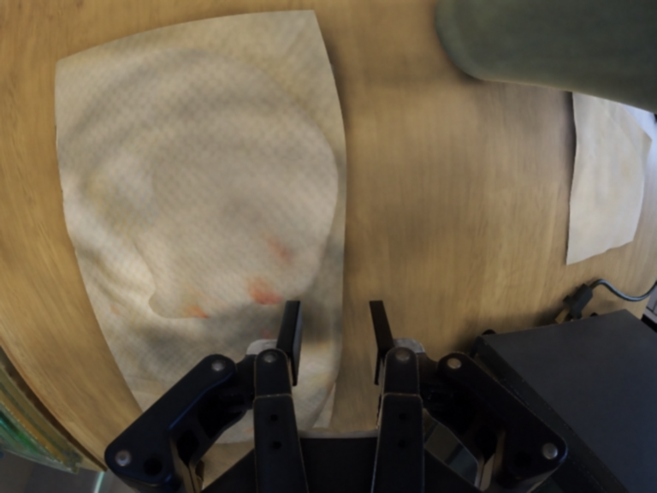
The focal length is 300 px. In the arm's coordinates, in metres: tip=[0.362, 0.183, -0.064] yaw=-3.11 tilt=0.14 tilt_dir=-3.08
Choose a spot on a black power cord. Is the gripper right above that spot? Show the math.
Black power cord: pixel (569, 312)
Going straight down, the gripper lands at: (333, 311)
Gap right in the picture ~ 0.202 m
Gap up in the picture ~ -0.036 m
Picture right, in the arm's axes = (cos(yaw), sin(yaw)) = (cos(-3.11), sin(-3.11)) = (-1.000, -0.032)
Picture up, in the arm's axes = (-sin(yaw), cos(yaw)) = (0.032, -1.000)
Move = gap right * picture right + gap up * picture up = 0.202 * (-1.000, -0.032) + (-0.036) * (0.032, -1.000) = (-0.203, 0.030) m
Goal = tip + move = (0.362, 0.183) + (-0.203, 0.030) = (0.159, 0.213) m
Length of the move = sqrt((-0.203)**2 + 0.030**2) = 0.205 m
Lined up (within 0.02 m)? 0.205 >= 0.02, so no
